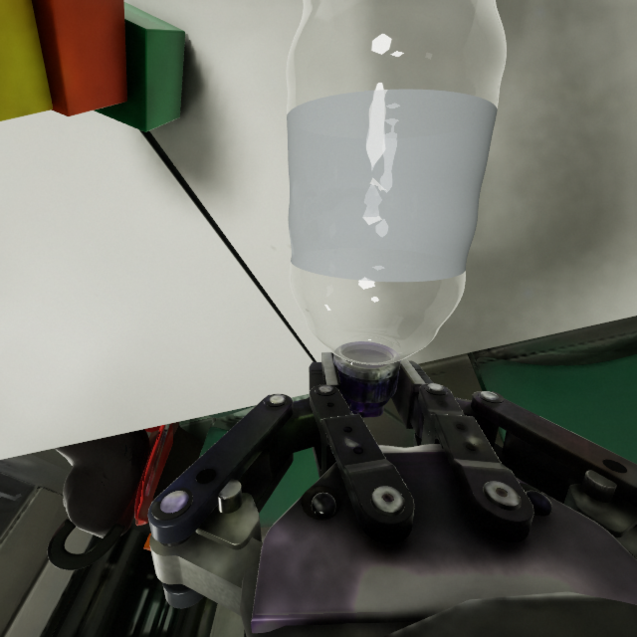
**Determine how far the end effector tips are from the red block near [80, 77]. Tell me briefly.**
It's 19.2 cm.

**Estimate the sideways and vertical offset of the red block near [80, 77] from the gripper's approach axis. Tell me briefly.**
You'd move 13.1 cm left and 13.9 cm up.

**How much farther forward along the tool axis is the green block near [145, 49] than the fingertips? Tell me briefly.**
5.0 cm along the approach axis.

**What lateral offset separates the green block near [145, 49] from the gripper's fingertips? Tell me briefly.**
11.2 cm left, roughly.

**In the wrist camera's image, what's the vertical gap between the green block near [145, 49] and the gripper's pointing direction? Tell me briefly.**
16.3 cm up relative to the gripper axis.

